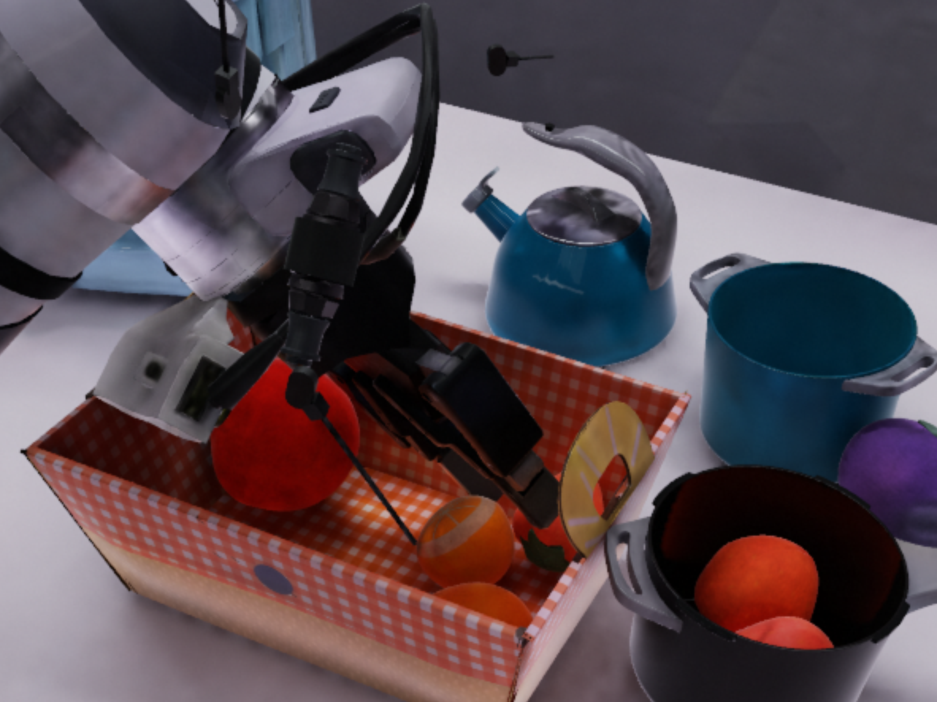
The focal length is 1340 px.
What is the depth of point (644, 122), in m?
1.55
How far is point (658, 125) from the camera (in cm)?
154.7
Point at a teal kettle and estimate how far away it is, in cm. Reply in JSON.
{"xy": [530, 274], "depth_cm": 81.9}
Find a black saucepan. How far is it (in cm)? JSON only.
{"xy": [738, 677], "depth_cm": 55.7}
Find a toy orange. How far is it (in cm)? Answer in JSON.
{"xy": [462, 549], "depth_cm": 63.6}
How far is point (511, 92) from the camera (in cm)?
161.2
